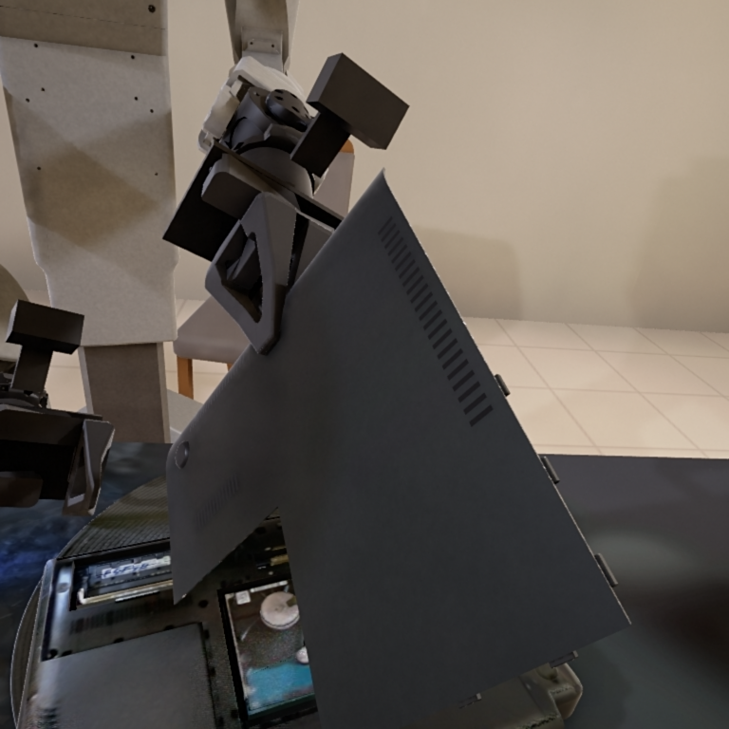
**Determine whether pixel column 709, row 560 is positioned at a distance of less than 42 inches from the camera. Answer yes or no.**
yes

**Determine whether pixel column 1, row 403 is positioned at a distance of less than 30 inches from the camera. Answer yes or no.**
yes

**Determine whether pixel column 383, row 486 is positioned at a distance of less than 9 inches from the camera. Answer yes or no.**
yes

